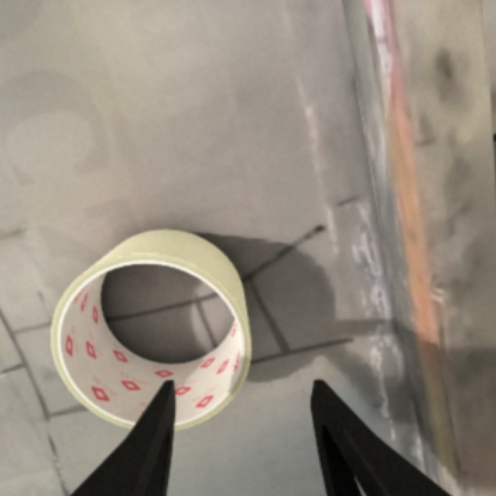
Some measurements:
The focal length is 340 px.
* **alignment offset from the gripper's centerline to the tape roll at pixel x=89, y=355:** left: 7.3 centimeters, down: 1.6 centimeters
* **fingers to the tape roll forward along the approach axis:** 3.5 centimeters
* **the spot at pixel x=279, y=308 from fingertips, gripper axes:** right: 2.4 centimeters, down: 1.1 centimeters, forward: 6.5 centimeters
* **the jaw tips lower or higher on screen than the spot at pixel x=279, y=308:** lower
